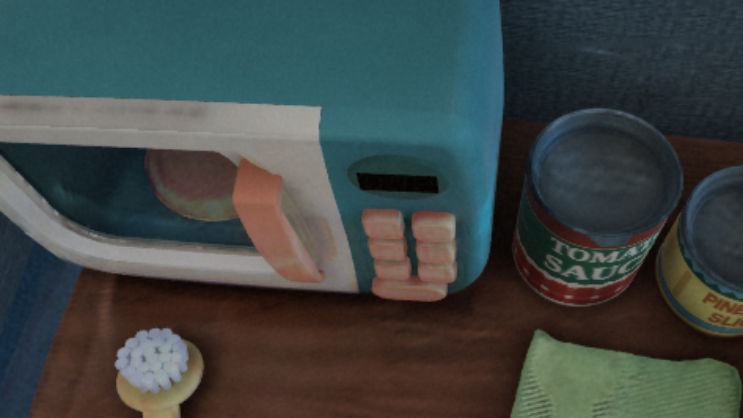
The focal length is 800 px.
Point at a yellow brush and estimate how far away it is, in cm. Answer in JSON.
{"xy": [162, 363], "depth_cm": 37.9}
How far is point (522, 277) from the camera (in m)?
0.42
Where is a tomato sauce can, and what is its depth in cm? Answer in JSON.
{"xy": [618, 159], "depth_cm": 36.4}
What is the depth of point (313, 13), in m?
0.30
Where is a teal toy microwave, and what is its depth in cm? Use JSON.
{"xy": [310, 150], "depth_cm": 28.7}
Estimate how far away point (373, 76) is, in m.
0.29
